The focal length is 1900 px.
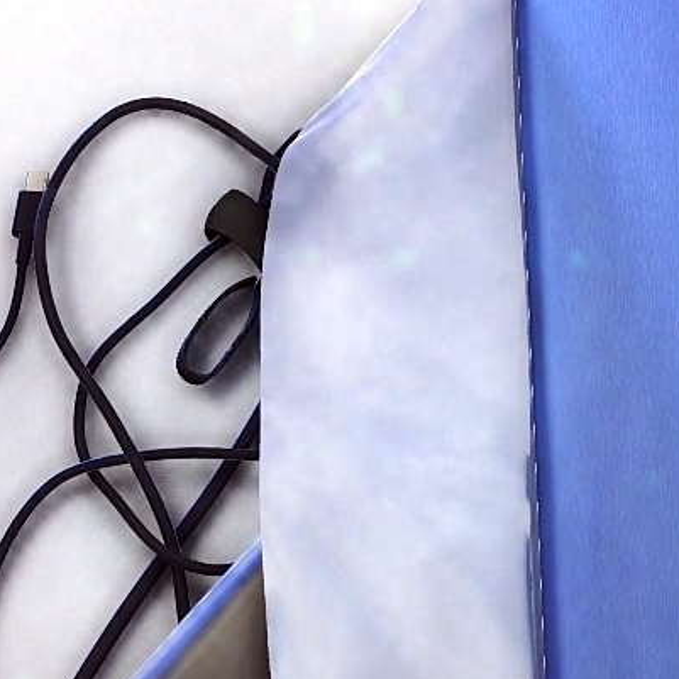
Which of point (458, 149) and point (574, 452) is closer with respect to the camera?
point (574, 452)

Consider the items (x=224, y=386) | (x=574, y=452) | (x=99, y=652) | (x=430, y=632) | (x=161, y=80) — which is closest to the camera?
(x=574, y=452)

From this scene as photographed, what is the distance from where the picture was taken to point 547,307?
60.4 centimetres

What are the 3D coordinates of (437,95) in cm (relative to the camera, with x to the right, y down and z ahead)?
(3.4, -8.5, 66.6)

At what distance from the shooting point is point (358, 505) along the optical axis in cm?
57.7

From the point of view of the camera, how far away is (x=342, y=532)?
0.574m

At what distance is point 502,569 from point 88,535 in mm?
141

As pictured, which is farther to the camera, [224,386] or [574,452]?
[224,386]

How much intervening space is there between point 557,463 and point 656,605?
18.3cm

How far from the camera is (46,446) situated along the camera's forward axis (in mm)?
645

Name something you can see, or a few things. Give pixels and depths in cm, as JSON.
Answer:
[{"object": "black cable", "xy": [24, 515], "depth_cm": 62.7}]

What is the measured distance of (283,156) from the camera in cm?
66.9

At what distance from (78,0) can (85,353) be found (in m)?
0.150

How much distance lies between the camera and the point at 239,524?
0.632 meters

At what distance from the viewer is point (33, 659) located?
2.007ft

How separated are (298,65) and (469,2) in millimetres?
70

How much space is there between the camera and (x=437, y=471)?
0.587m

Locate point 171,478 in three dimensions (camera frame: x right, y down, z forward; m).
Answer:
(-0.056, 0.047, 0.639)
